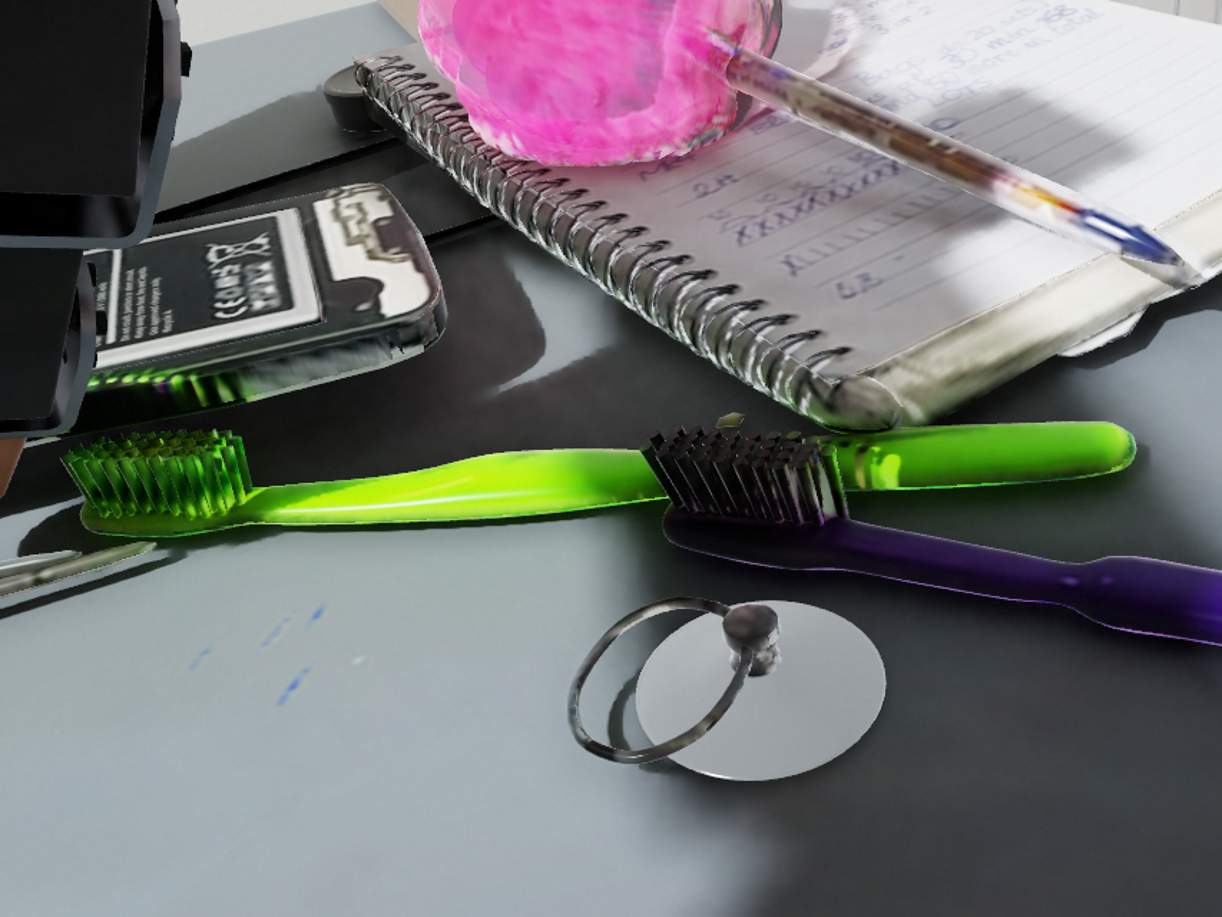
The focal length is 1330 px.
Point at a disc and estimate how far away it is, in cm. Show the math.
Position in the image: (752, 717)
Edge pixels: (571, 681), (883, 696)
Apparent size = sqrt((883 - 571)^2 + (696 - 681)^2) = 312 px
Physical size ≈ 4.1 cm
Distance = focal length * physical size / apparent size = 1330 * 4.1 / 312 = 17.5 cm
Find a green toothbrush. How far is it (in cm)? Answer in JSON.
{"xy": [205, 466], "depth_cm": 22.3}
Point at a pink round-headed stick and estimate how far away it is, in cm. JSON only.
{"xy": [695, 73], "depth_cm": 27.8}
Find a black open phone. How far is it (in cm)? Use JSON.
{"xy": [350, 247], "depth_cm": 26.8}
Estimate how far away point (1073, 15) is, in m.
0.321
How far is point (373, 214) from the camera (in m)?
0.280
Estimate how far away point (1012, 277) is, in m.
0.233
